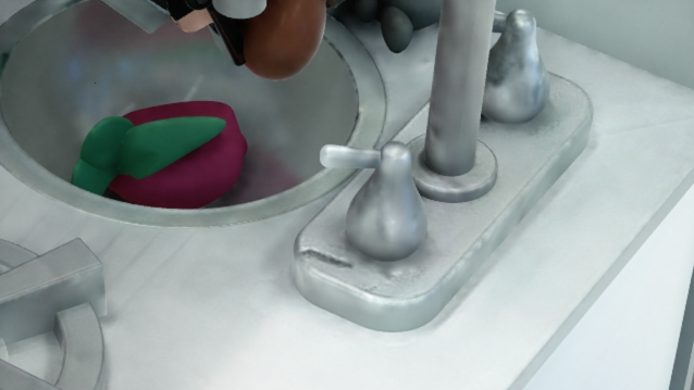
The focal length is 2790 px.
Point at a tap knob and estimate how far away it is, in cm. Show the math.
Pixel: (380, 234)
Endpoints: (363, 147), (392, 261)
Apparent size = √((392 - 363)² + (261 - 147)²) = 118 px
Real size ≈ 4.5 cm
Depth = focal length × real size / apparent size = 2790 × 4.5 / 118 = 106.4 cm
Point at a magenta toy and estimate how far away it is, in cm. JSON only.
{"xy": [116, 153], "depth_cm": 109.8}
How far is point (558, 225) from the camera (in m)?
1.058
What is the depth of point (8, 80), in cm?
111.2
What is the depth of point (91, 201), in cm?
104.7
